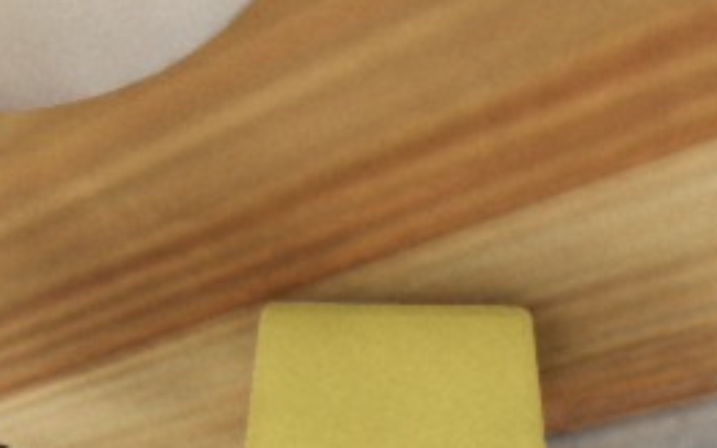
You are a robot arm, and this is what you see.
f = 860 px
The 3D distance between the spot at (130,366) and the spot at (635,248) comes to 0.064 m.
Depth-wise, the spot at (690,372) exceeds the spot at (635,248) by 0.021 m.
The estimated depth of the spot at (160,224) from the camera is 0.086 m.
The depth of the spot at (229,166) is 0.079 m.
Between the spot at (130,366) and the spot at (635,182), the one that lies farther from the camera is the spot at (130,366).
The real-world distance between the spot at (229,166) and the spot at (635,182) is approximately 0.037 m.
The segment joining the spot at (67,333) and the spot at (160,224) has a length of 0.027 m.
